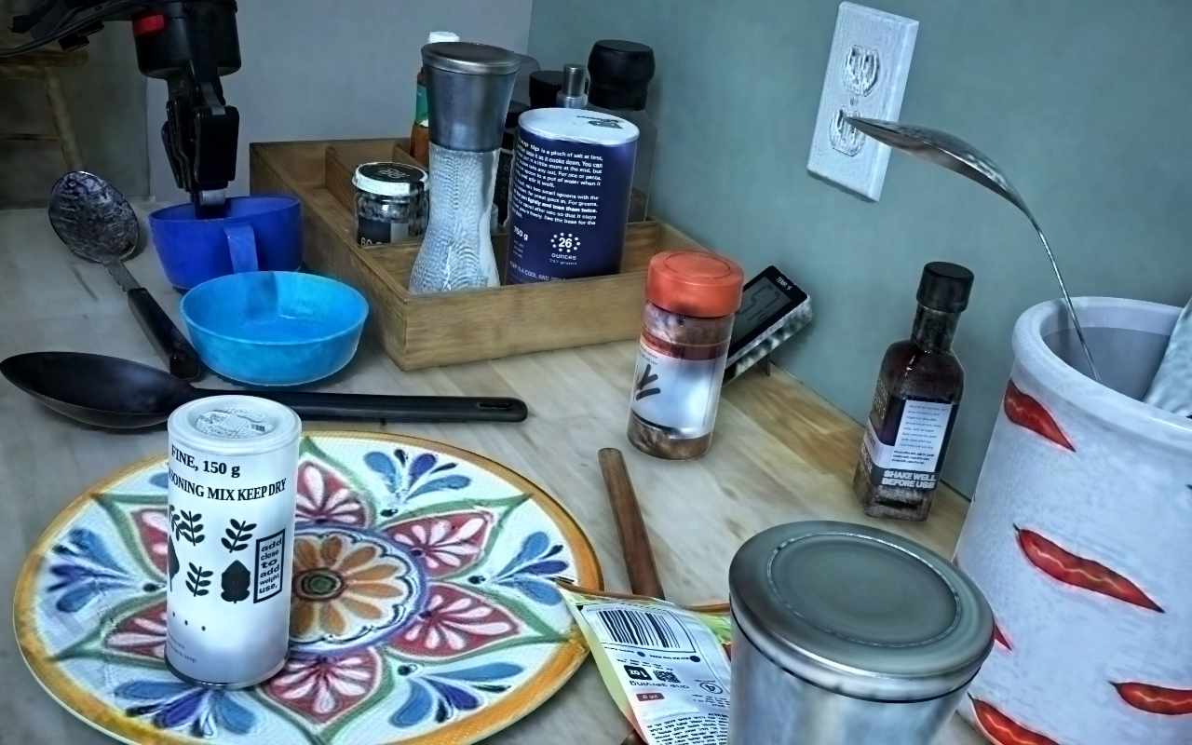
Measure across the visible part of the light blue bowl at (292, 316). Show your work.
Actual span ≈ 10.5 cm
Edge pixels: (187, 328), (362, 328)
Apparent span = 362 − 187 = 175 px
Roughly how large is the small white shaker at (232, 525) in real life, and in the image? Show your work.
Actual span ≈ 12.0 cm
Edge pixels: (230, 689), (235, 394)
Apparent span = √((235 − 230)² + (689 − 394)²) = 295 px
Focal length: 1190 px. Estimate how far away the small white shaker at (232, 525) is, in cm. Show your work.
Depth = focal length × actual span ÷ apparent span = 1190 × 12.0 ÷ 295 = 48.4 cm
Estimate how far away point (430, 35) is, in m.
1.042
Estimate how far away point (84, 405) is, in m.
0.689
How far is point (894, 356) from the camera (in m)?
0.662
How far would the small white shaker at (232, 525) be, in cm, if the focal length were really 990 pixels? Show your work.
Depth = focal length × actual span ÷ apparent span = 990 × 12.0 ÷ 295 = 40.3 cm
